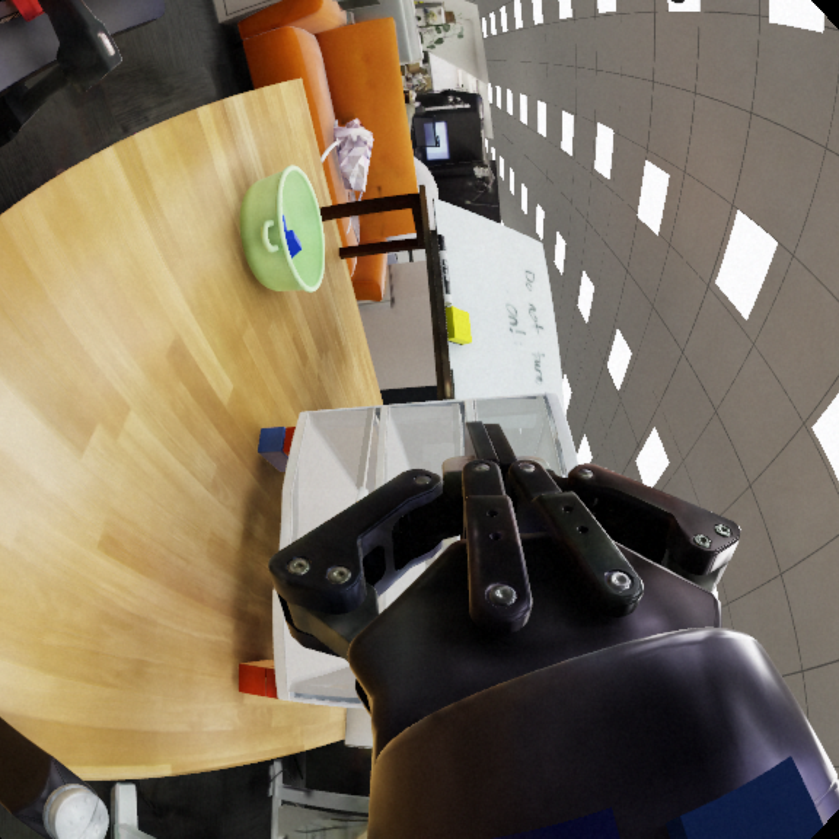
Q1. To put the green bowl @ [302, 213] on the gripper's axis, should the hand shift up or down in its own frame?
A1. In the gripper's own frame, pointing straight at the green bowl @ [302, 213] requires the gripper to move up.

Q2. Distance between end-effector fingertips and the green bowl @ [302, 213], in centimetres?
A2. It measures 44.8 centimeters.

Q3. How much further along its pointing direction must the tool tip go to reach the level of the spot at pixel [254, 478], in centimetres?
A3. The spot at pixel [254, 478]: 18.2 centimeters.

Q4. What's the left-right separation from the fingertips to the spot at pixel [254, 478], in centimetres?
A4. Maybe 18.9 centimeters left.

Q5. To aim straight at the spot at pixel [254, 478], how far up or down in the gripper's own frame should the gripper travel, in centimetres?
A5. Move 13.1 centimeters down.

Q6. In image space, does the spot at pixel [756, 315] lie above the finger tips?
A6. Yes.

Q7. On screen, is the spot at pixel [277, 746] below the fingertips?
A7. Yes.

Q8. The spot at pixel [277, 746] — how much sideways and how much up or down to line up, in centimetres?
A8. Move 17.4 centimeters left and 38.1 centimeters down to align with the spot at pixel [277, 746].

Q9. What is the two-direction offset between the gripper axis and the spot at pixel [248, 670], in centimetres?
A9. Shift 17.6 centimeters left and 24.8 centimeters down.

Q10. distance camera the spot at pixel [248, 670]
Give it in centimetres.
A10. Its depth is about 29.5 centimeters.

